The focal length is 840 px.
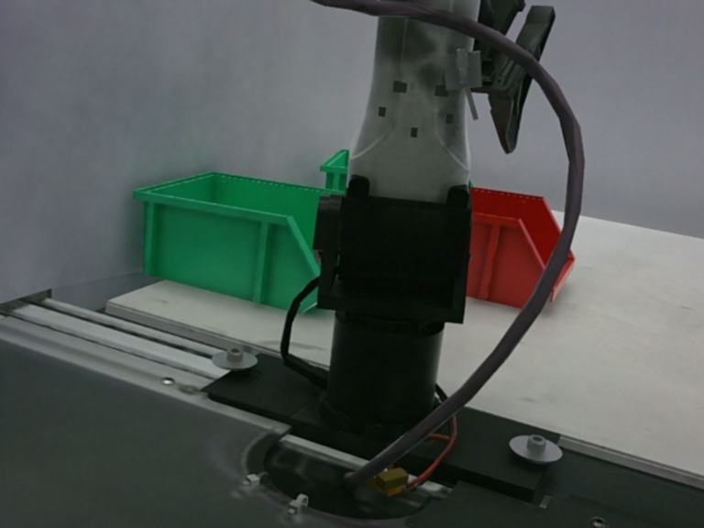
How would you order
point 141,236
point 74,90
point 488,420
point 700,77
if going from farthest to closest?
point 700,77, point 141,236, point 74,90, point 488,420

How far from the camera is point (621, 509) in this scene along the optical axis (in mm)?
430

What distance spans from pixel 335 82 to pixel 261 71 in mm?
169

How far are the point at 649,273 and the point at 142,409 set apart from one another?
0.615 meters

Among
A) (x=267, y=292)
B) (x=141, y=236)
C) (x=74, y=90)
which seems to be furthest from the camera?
(x=141, y=236)

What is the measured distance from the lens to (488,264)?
0.726 metres

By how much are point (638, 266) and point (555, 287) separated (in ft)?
0.835

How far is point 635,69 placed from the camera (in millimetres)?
1131

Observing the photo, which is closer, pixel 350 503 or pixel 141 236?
pixel 350 503

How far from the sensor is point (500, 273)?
0.731 metres

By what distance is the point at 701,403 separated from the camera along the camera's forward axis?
574mm

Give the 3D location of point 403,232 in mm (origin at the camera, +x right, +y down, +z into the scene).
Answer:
(27, -17, 444)

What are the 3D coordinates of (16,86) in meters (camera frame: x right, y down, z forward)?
(-0.228, -0.120, 0.570)

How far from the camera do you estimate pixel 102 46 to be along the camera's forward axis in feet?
2.085

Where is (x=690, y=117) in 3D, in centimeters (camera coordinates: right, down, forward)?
(44.9, -19.4, 111.4)

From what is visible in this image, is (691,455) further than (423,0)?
Yes

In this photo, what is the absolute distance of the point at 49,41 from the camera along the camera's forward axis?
58.8 centimetres

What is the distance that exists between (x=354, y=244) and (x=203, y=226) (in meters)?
0.255

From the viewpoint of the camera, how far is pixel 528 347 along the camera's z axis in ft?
2.106

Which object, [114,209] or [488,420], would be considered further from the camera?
[114,209]

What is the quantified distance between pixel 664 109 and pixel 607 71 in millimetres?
91

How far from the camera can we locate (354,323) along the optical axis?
1.514 feet

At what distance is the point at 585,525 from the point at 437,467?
79 millimetres
